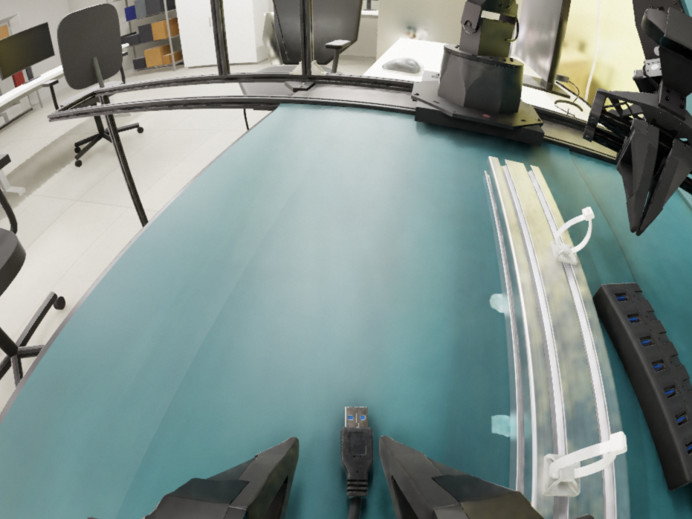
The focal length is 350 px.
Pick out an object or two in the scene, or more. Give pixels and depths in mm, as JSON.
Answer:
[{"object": "computer monitor", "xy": [548, 15], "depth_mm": 718}, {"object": "black usb hub", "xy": [616, 302], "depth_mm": 210}, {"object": "black usb plug", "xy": [350, 442], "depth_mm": 157}, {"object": "mouse", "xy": [400, 64], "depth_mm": 815}]

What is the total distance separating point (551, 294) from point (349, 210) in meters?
0.183

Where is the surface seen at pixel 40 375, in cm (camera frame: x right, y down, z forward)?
(-21.5, 8.0, 17.4)

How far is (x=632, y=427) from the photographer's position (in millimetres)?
158

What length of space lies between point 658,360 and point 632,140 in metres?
0.179

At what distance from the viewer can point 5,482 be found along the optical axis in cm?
11.3

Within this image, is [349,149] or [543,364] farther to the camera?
[349,149]

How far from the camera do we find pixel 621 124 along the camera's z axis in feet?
0.758

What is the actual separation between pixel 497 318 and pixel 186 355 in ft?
0.679

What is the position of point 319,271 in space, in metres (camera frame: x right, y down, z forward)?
(-0.019, 0.008, 0.257)

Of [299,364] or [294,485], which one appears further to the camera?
[299,364]

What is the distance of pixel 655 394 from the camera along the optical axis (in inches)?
6.08

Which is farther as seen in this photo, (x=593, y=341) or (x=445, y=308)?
(x=445, y=308)

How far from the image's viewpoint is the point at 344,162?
0.382 meters

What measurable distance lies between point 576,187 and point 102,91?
3.660 feet

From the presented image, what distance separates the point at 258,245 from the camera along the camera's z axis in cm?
27.7

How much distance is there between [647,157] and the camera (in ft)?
0.693

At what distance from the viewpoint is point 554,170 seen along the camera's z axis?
0.402 m
